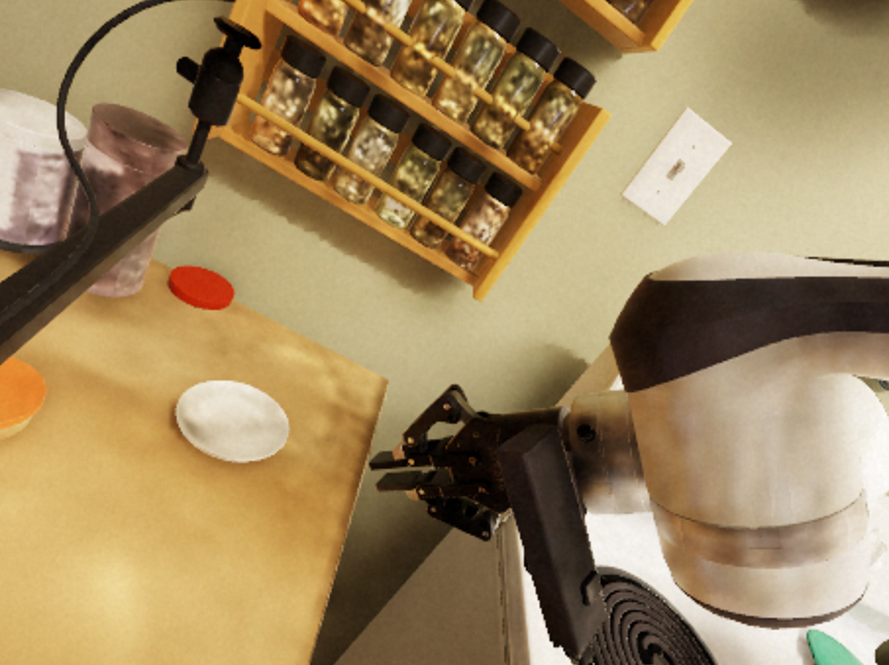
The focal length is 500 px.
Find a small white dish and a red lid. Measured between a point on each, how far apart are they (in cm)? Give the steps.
Small white dish: at (209, 420), depth ≈ 48.3 cm
Red lid: at (210, 295), depth ≈ 61.4 cm
Difference in the image plane ≈ 15.2 cm
Depth difference = 61.4 - 48.3 = 13.1 cm
Distance = √(difference in the image plane² + depth difference²) = √(15.2² + 13.1²) = 20.1 cm
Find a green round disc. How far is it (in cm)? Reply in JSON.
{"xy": [846, 664], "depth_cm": 77.8}
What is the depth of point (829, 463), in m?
0.207
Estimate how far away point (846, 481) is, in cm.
21.2
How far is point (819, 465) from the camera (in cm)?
20.6
